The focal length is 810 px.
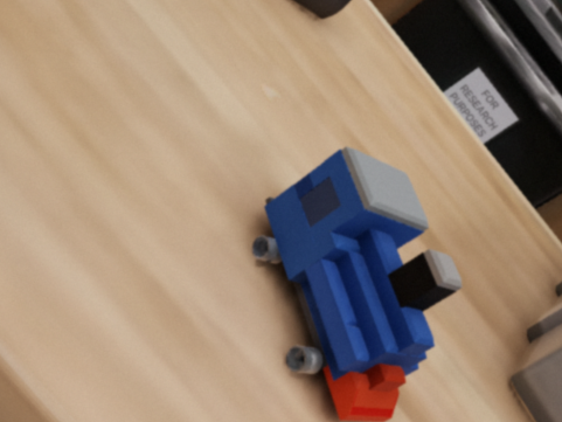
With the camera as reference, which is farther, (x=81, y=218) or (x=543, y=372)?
(x=543, y=372)

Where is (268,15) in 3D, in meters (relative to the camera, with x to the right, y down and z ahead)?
(-0.009, -0.132, 0.552)

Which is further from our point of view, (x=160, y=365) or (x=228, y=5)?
(x=228, y=5)

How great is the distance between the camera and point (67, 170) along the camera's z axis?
313 mm

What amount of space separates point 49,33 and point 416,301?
19.5 centimetres

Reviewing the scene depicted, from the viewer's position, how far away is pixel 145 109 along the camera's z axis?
1.235 feet

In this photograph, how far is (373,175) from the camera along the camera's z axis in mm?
358

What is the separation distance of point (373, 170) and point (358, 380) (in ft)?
0.302

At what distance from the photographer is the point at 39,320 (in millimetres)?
263

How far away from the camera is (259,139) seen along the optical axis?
444 mm

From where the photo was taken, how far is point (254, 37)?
0.514 metres

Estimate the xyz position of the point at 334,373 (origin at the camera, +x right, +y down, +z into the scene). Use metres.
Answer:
(0.023, 0.069, 0.346)

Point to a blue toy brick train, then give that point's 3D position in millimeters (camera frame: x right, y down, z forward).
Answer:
(353, 297), at (31, 37, 348)

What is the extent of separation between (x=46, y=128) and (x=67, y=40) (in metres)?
0.061

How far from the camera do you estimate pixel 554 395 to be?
1.614 feet

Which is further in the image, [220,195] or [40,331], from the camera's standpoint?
[220,195]

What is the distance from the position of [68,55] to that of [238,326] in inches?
5.47

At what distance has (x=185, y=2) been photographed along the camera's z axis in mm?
468
